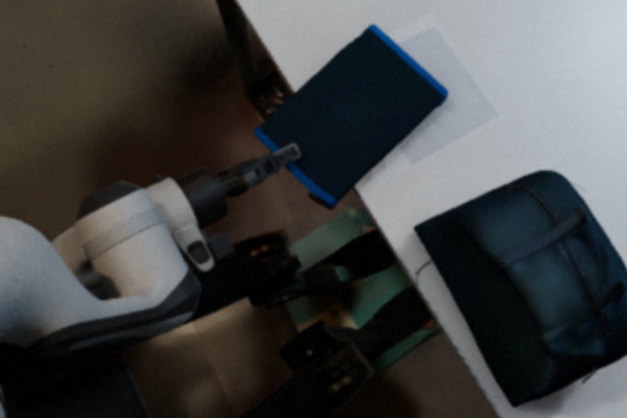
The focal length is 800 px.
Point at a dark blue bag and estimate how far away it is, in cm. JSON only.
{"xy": [561, 284], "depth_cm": 85.3}
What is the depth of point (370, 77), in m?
1.147
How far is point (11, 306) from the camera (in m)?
0.673
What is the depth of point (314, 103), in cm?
113.5
